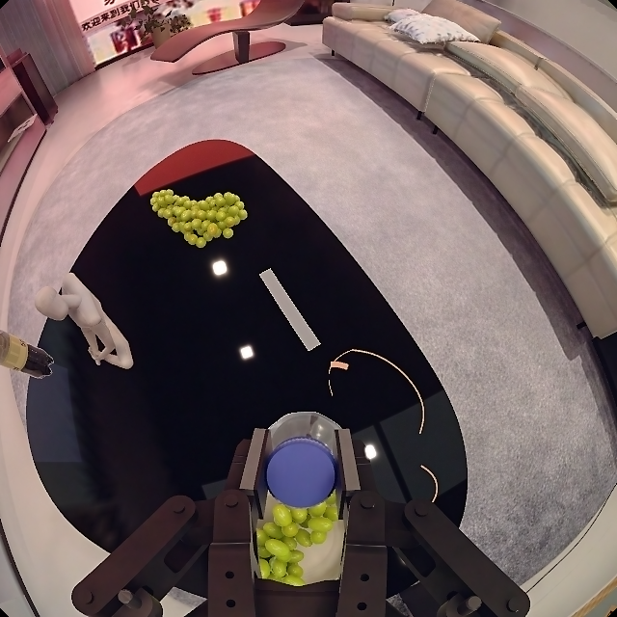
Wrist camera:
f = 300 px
Q: Is it the case that the leather furniture at pixel (x=570, y=116) lies farther from the camera than the seated figurine at pixel (x=84, y=300)? Yes or no?
A: Yes
Q: Estimate how far the leather furniture at pixel (x=570, y=116) lies from the seated figurine at pixel (x=84, y=300) in the physical scene. A rough figure will do. Write numbers in words.
A: One hundred seventy-seven centimetres
Q: How far from the camera would you say the white pillow at pixel (x=422, y=40) is? A rough figure will do. Write numbers in words.
A: One hundred eleven centimetres
